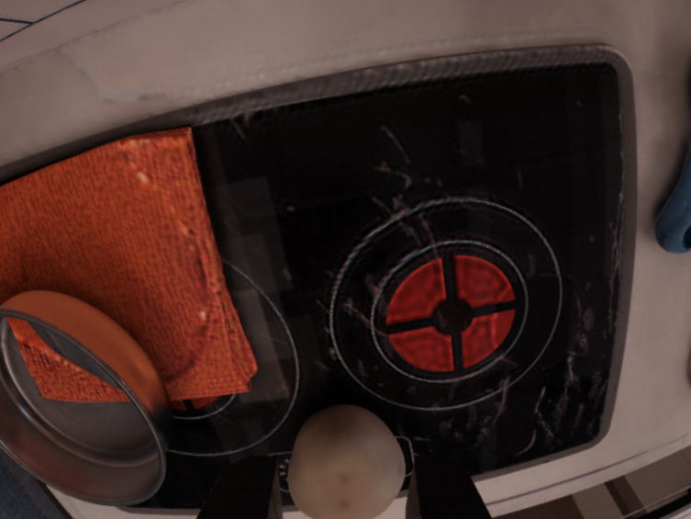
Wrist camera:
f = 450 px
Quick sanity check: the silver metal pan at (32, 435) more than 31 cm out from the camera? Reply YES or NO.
NO

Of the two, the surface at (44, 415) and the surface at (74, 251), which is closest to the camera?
surface at (74, 251)

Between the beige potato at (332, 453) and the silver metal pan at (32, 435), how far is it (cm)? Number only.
15

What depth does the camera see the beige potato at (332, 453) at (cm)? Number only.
15

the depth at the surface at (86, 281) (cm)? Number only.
15

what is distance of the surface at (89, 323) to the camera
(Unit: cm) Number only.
14

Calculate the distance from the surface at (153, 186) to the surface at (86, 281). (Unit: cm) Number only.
5

